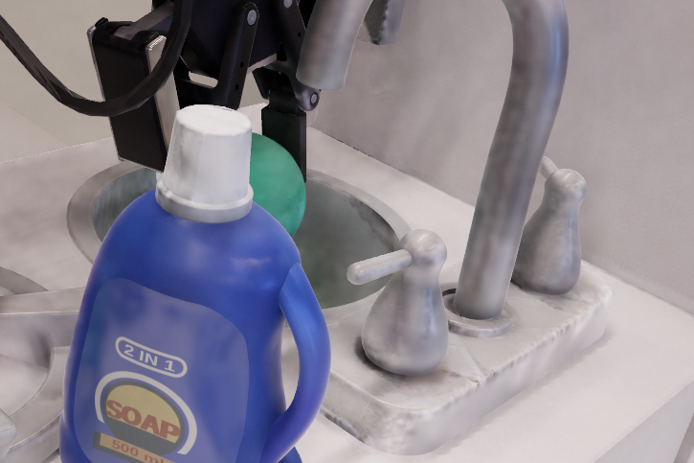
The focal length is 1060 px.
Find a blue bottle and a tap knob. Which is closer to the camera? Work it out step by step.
Blue bottle: pixel (212, 432), depth ≈ 28.1 cm
Tap knob: pixel (541, 249), depth ≈ 43.3 cm
Comparison: 28.1 < 43.3
Closer to the camera: blue bottle
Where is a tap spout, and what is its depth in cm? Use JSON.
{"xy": [507, 156], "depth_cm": 37.7}
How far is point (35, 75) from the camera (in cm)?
36.6
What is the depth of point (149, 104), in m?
0.391
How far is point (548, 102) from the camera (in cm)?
36.7
